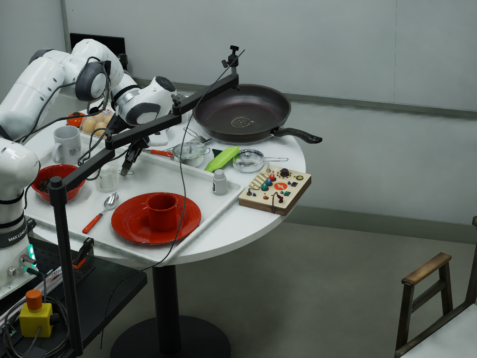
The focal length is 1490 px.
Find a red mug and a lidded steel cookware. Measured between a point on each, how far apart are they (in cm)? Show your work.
Red mug: at (162, 216), depth: about 418.9 cm
Lidded steel cookware: at (256, 155), depth: about 449.7 cm
Difference across the image: about 32.2 cm
Depth difference = 449.7 - 418.9 = 30.8 cm
Total distance = sqrt(difference across the image^2 + depth difference^2) = sqrt(32.2^2 + 30.8^2) = 44.6 cm
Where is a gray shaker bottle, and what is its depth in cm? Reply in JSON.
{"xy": [221, 188], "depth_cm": 435.8}
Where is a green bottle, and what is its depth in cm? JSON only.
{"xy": [227, 156], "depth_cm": 448.2}
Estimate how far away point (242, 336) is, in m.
4.974
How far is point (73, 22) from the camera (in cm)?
528.1
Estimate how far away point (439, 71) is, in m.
5.016
